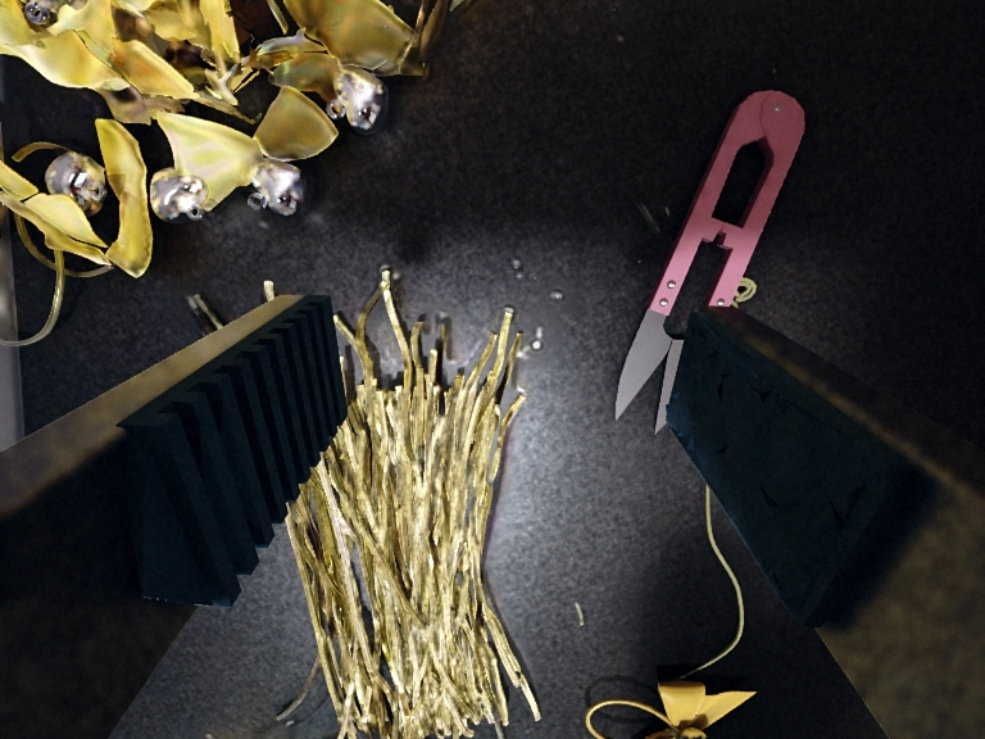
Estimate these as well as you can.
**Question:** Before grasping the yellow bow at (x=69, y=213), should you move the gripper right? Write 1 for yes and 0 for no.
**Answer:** 0

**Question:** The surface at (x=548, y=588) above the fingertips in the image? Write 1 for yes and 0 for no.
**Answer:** 0.

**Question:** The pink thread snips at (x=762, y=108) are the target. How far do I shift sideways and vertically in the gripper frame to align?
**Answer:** The sideways and vertical offset from the gripper's axis to the pink thread snips at (x=762, y=108) is 7.6 centimeters to the right and 4.8 centimeters up.

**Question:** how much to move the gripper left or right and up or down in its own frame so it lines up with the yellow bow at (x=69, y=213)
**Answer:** In the gripper's frame, pointing the fingers straight at the yellow bow at (x=69, y=213) calls for a shift of 11.9 centimeters to the left and 2.1 centimeters up.

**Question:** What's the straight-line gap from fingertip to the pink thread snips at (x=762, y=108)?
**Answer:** 11.8 centimeters, roughly.

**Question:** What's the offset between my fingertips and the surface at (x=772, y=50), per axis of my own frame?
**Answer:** Shift 8.0 centimeters to the right, 6.3 centimeters up and 8.6 centimeters forward.

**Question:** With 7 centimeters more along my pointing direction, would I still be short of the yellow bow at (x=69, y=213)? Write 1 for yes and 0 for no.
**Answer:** 0

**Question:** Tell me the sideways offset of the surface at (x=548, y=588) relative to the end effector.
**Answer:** About 1.8 centimeters to the right, I think.

